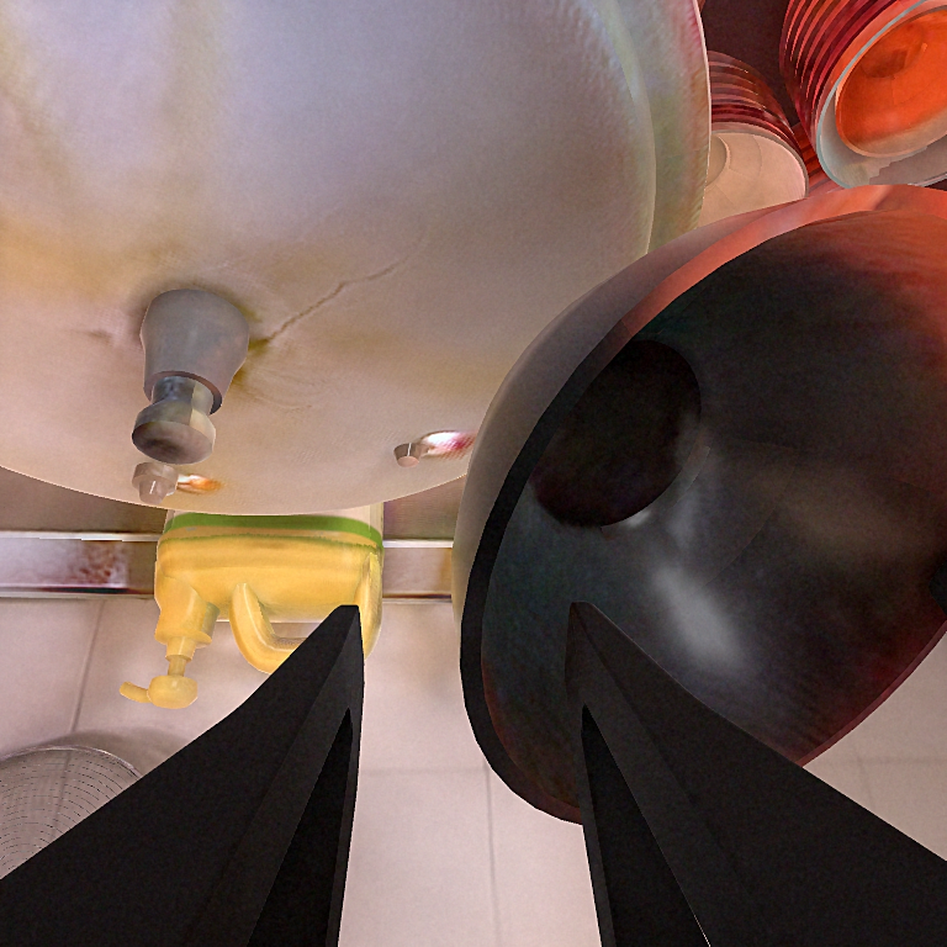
Question: Along the approach axis only, how far from the fingertips to the surface at 688,640 in centimeters?
Answer: 4.6

Question: If the end effector wanted to touch the pressure regulator weight, how should it shift along each of its own axes in centimeters? Use signs: + is right and up and forward.
Answer: (-6.9, 0.7, 10.7)

Question: Under 8 cm from my fingertips to the surface at 107,104?
Answer: No

Question: Which way is the surface at 207,12 from the hand, and how far along each of the hand's axes in centimeters? Positive means right and up and forward.
Answer: (-5.0, 8.2, 9.5)

Question: In the gripper frame, how far must I translate up or down so I'm aligned with the surface at 688,640 in centimeters? Positive means up.
Answer: -4.4

Question: distance left right from fingers to the surface at 688,640 in centimeters? Positive means right.
Answer: 5.2

